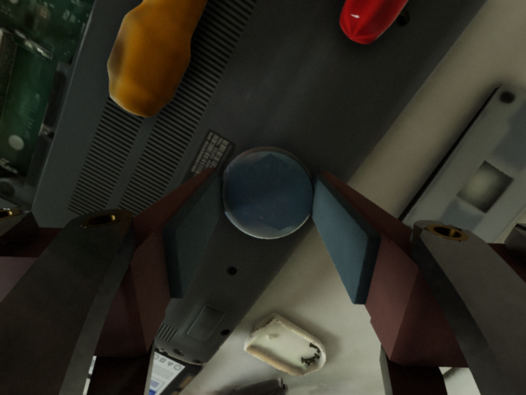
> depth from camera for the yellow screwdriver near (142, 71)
Roughly 8.4 centimetres
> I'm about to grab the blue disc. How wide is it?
Roughly 4.2 centimetres
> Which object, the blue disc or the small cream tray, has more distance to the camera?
The small cream tray
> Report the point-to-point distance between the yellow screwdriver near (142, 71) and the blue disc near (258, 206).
Roughly 6.9 centimetres
